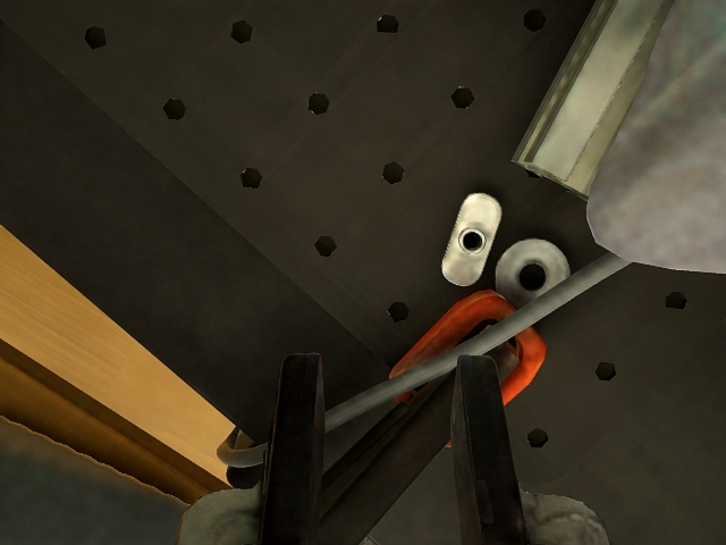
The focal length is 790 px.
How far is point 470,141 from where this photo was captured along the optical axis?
0.653ft

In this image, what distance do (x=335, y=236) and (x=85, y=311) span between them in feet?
2.70

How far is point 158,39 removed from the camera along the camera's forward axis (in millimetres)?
196

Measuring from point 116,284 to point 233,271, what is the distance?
0.03 meters

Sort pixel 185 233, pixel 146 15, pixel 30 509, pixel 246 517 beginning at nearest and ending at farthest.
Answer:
1. pixel 246 517
2. pixel 146 15
3. pixel 185 233
4. pixel 30 509

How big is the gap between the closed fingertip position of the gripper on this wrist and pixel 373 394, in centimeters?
5.1

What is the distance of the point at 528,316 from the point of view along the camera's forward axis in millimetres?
185

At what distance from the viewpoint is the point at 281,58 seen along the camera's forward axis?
0.20m

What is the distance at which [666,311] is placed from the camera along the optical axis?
0.676 feet

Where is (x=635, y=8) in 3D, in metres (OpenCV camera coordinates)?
(0.059, -0.057, 0.171)

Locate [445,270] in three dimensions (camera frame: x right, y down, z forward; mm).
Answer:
(21, 0, 201)

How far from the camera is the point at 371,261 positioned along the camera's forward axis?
0.20m

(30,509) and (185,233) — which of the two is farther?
(30,509)

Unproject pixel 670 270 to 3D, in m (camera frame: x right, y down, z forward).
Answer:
(0.079, 0.000, 0.204)

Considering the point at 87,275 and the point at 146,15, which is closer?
the point at 146,15

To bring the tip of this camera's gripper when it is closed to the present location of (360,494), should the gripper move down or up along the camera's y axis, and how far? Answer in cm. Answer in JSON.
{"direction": "down", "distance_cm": 3.0}

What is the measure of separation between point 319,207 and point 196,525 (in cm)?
10.3

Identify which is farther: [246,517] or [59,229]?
[59,229]

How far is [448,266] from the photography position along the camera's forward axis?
0.660 feet

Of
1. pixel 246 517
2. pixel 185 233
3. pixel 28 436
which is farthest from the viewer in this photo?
pixel 28 436

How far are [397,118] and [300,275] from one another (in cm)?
4.7

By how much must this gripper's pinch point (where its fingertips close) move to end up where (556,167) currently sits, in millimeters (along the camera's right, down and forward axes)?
(38, -44, 31)

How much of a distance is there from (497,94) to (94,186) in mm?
109

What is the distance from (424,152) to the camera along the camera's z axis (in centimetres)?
20.0

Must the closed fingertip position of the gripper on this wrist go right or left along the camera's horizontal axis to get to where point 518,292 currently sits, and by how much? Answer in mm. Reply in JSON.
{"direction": "right", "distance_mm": 35}

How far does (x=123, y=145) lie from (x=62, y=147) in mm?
16

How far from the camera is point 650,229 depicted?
0.248 ft
